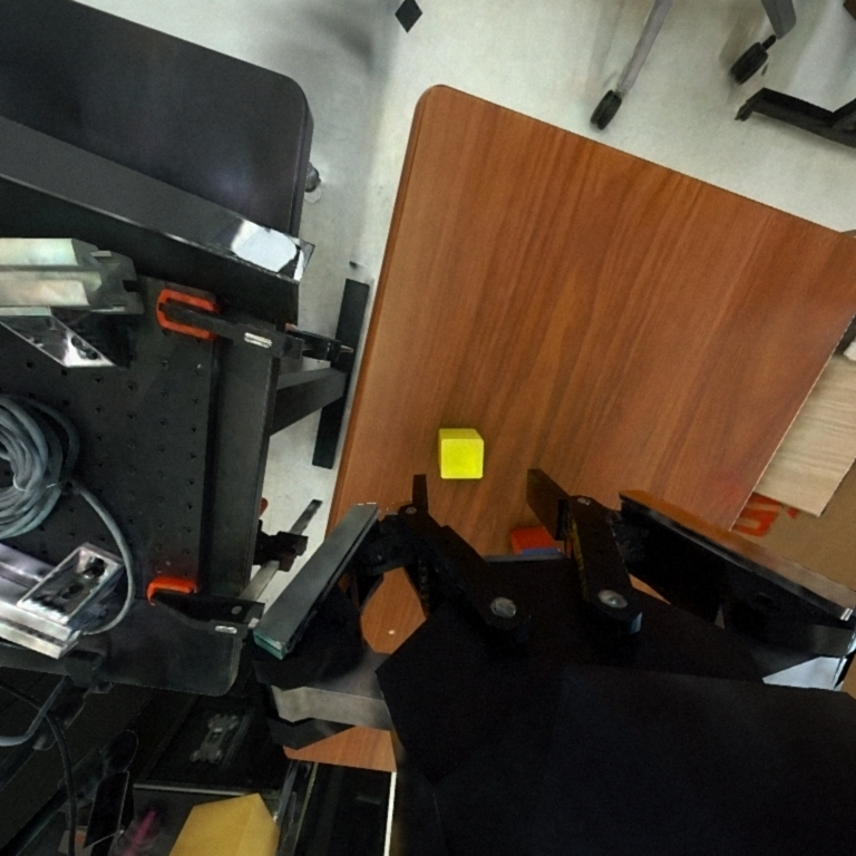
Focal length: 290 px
* **left-right and up-down from the tool axis to the red arch block seen at (522, 538):** Right by 2.0 inches / down by 2.7 inches.
* **the spot at pixel (616, 152) up/down from approach axis (gripper frame):** Up by 7.8 inches.
* **the coiled grey cable seen at (38, 465) sideways distance from gripper:** Left by 12.8 inches.
* **jaws-to-yellow block seen at (461, 449) translation:** Left by 0.1 inches / up by 0.4 inches / forward by 1.1 inches.
* **gap fingertips the spot at pixel (415, 153):** 8.1 inches.
* **L/R of the spot at pixel (616, 152) w.r.t. gripper:** Right.
* **remaining stroke from the fingertips to the coiled grey cable seen at (38, 465):** 2.4 inches.
